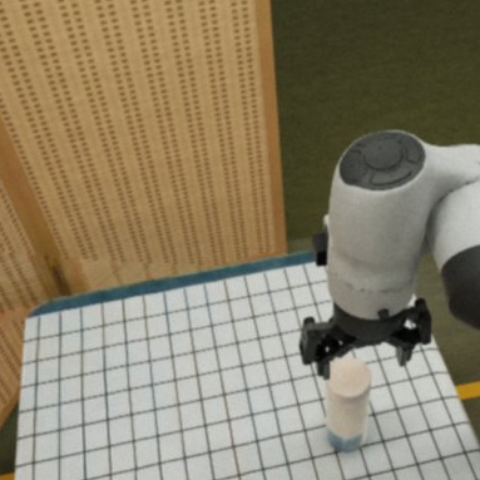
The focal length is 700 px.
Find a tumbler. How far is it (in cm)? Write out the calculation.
Location: (351, 420)
Endpoints: (325, 421), (366, 423)
Size in pixels = sqrt((366 - 325)**2 + (423 - 421)**2) = 41 px
Real size ~ 6.0 cm
Depth = focal length * real size / size in pixels = 700 * 6.0 / 41 = 102.4 cm
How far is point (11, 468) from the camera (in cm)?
184.1
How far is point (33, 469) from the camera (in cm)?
107.9
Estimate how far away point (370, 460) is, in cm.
106.5
